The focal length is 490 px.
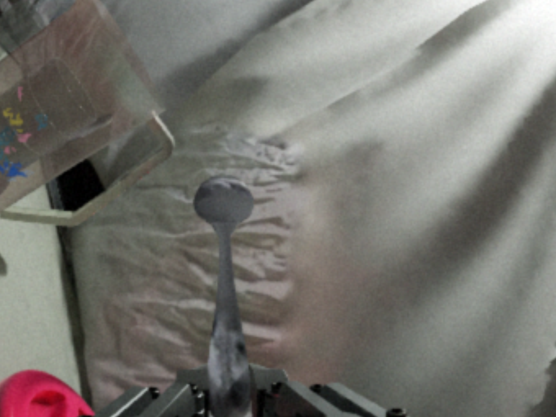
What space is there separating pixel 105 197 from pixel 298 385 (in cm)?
36.4

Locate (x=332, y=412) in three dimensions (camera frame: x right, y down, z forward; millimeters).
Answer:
(16, 55, 125)

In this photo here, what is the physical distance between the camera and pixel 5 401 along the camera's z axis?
0.284 metres

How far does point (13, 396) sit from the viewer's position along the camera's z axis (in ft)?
0.958

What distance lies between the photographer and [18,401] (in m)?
0.293

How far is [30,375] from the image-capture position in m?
0.326

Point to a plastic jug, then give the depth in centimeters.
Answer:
[77, 94], 36.7 centimeters

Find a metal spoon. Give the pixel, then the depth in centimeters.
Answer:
(228, 211), 30.1 centimeters

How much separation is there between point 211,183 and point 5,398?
209 mm

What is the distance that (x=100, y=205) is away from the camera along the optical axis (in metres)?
0.463

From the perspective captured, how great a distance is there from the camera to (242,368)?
0.219 m

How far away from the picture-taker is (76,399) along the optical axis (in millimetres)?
366

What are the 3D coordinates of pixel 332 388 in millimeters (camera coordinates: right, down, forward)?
(18, 55, 145)

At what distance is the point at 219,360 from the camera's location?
221 millimetres
